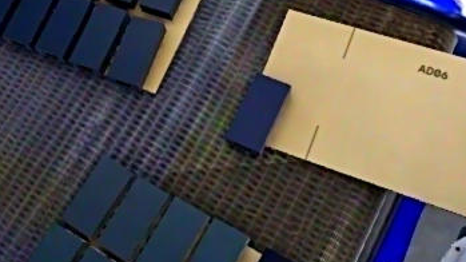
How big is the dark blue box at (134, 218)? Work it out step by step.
Physical size ~ 15.3 cm
Edge pixels: (113, 253), (155, 186)
Size in the image = sqrt((155 - 113)**2 + (253 - 186)**2) = 79 px
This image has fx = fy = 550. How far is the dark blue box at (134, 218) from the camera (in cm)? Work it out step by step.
Depth = focal length * physical size / size in the image = 550 * 15.3 / 79 = 106.5 cm
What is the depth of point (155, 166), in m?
1.156
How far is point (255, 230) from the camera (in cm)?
107.9
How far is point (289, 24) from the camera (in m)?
1.194
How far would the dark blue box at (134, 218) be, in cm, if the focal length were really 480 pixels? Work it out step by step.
Depth = focal length * physical size / size in the image = 480 * 15.3 / 79 = 93.0 cm
